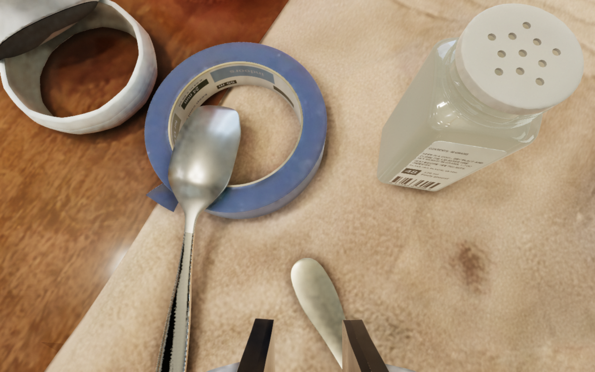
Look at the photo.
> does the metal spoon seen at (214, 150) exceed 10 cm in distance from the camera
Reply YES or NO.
YES.
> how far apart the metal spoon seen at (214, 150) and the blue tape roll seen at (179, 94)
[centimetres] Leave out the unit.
4.9
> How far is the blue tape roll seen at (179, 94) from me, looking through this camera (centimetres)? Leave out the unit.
18.7
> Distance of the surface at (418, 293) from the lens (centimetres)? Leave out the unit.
18.2
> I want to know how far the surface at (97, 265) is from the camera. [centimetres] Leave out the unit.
18.9
